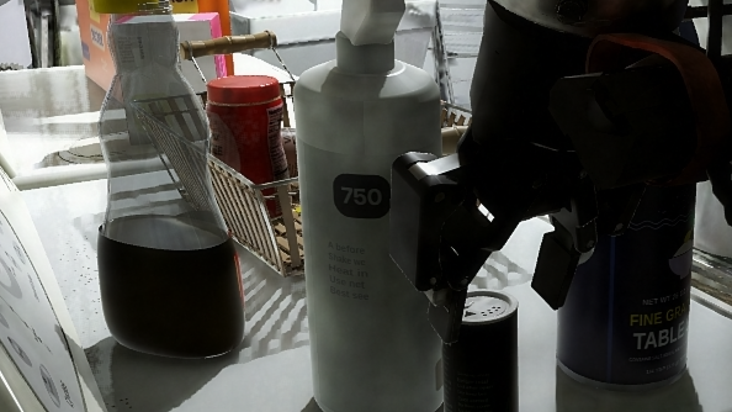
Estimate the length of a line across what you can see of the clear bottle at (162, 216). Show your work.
Actual span: about 22.4 cm
Endpoints: (136, 11), (180, 357)
Apparent span = sqrt((180 - 136)^2 + (357 - 11)^2) = 349 px
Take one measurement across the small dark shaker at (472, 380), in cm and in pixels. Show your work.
Actual span: about 4.0 cm
Endpoints: (442, 381), (518, 380)
Apparent span = sqrt((518 - 442)^2 + (381 - 380)^2) = 76 px
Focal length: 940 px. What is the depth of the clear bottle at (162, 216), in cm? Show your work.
Depth = focal length * actual span / apparent span = 940 * 22.4 / 349 = 60.3 cm
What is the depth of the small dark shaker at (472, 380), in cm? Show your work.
Depth = focal length * actual span / apparent span = 940 * 4.0 / 76 = 49.5 cm
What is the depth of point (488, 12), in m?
0.385
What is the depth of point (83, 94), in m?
1.387
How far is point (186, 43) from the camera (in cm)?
99.0
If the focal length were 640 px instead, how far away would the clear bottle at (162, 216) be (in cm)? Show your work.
Depth = focal length * actual span / apparent span = 640 * 22.4 / 349 = 41.1 cm
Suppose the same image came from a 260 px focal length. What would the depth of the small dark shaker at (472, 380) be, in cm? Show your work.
Depth = focal length * actual span / apparent span = 260 * 4.0 / 76 = 13.7 cm
